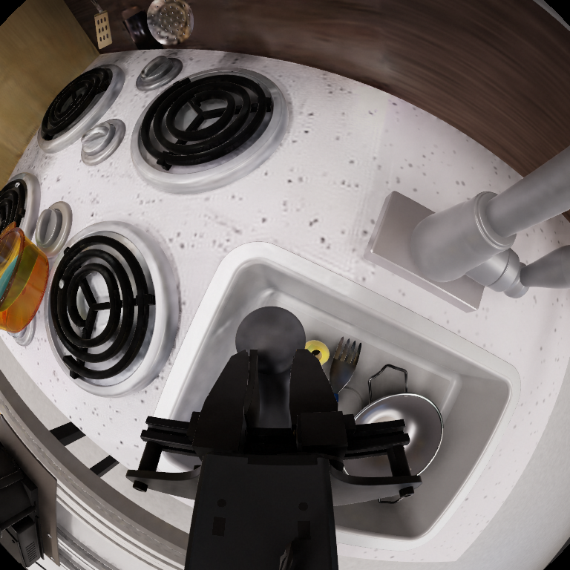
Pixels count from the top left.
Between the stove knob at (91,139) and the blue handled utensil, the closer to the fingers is the blue handled utensil.
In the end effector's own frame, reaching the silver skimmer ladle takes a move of seven centimetres to the left, nineteen centimetres up and twelve centimetres forward.
